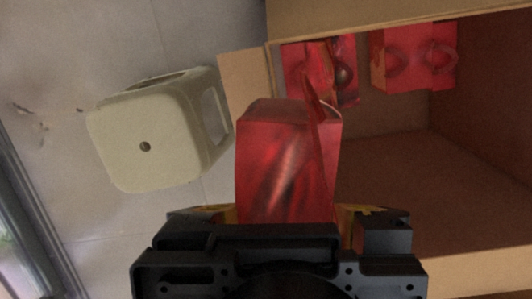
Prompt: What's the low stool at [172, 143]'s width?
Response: 313 millimetres

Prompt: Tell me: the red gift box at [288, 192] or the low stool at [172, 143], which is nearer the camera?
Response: the red gift box

